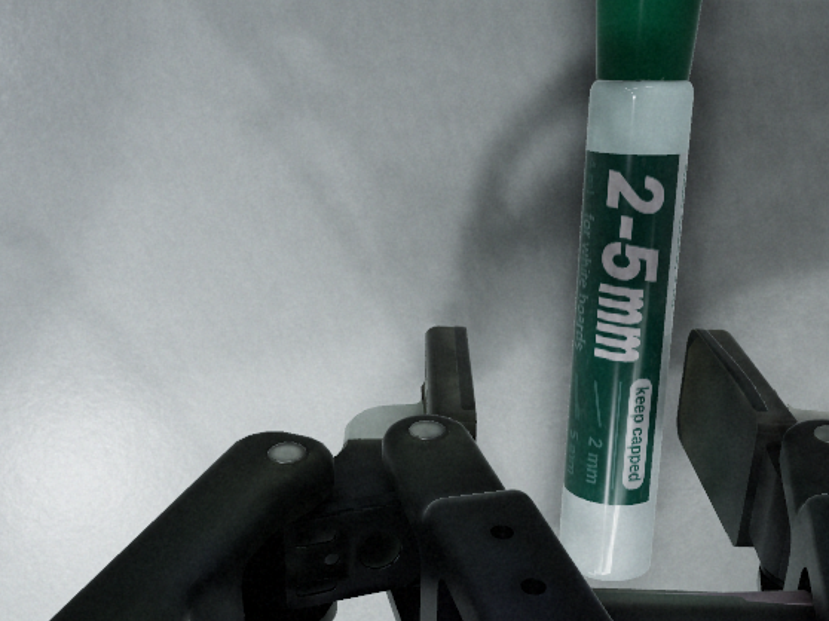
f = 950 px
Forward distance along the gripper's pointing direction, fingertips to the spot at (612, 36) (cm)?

0.7 cm

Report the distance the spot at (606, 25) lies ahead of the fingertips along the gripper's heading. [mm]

9 mm

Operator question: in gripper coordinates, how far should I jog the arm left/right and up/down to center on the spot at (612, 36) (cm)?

right: 0.3 cm, then up: 5.8 cm

